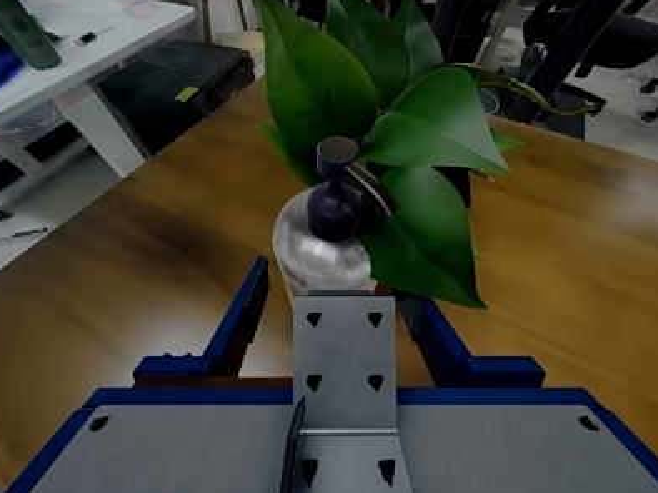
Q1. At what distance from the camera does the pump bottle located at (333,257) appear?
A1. roughly 14.3 cm

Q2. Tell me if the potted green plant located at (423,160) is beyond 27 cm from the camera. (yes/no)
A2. no

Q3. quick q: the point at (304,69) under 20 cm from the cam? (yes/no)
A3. yes

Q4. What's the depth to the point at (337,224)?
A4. roughly 12.9 cm

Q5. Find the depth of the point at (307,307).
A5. roughly 7.1 cm

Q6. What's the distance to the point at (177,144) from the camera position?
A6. roughly 34.9 cm

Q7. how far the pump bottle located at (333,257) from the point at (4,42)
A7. roughly 68.6 cm

